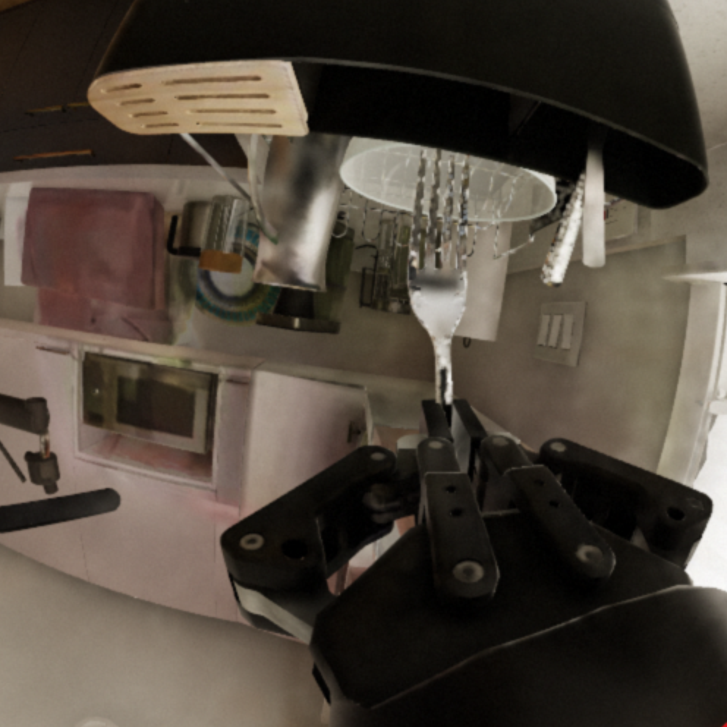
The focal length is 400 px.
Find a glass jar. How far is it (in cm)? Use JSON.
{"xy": [226, 224], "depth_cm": 97.6}
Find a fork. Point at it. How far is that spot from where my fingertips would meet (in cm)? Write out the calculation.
Where the fingertips would meet: pixel (441, 422), depth ≈ 16.6 cm
Fork: pixel (436, 289), depth ≈ 16.3 cm
Forward = object depth − fingertip depth = 16.3 − 16.6 = -0.3 cm
Right of the fingertips ≈ -0.3 cm
Down from the fingertips ≈ -5.5 cm
Total distance = √(forward² + right² + down²) = √((-0.3)² + (-0.3)² + (-5.5)²) = 5.5 cm
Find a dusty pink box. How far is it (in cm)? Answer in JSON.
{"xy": [97, 227], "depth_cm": 95.0}
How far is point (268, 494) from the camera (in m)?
1.229
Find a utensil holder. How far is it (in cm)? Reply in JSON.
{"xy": [553, 31], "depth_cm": 11.3}
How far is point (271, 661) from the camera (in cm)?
113.9
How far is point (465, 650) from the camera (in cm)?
5.2
